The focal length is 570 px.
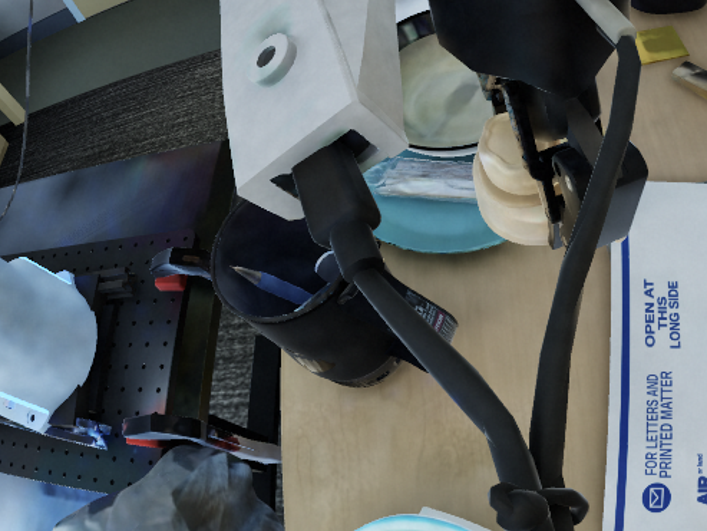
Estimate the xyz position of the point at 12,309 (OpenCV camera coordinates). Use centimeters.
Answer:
(-33.0, 4.5, 47.9)

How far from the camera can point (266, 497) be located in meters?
1.148

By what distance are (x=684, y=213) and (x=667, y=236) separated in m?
0.031

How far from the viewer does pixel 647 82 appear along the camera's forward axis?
535 millimetres

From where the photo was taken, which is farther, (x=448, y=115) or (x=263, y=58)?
(x=448, y=115)

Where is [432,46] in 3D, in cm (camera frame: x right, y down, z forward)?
(8.1, -24.3, 59.3)

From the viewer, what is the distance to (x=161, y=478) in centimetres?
42.4

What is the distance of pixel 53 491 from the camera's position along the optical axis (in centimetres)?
55.6

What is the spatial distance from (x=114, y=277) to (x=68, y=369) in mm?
120

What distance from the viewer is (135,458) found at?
0.526 meters

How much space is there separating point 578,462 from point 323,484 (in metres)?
0.211

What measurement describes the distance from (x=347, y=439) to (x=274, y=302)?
132mm

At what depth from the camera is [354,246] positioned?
0.370 ft

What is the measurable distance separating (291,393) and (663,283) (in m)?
0.338

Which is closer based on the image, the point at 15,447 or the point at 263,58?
the point at 263,58

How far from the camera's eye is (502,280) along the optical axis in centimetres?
48.9

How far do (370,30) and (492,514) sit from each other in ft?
1.276

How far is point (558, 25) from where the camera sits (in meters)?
0.150

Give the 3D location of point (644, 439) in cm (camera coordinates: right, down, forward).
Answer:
(21.1, 13.5, 36.9)

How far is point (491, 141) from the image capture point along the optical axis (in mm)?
257
